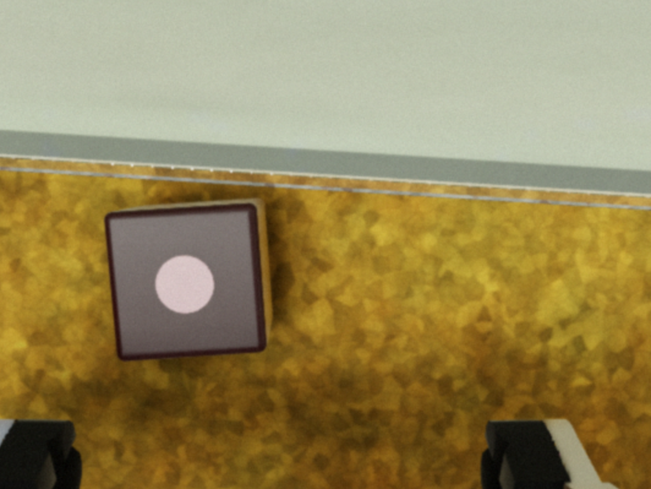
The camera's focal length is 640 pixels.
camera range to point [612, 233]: 19 centimeters
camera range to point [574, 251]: 19 centimeters
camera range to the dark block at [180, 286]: 15 centimeters
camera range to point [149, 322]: 15 centimeters
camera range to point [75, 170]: 18 centimeters
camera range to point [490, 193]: 19 centimeters
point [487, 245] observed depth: 19 centimeters
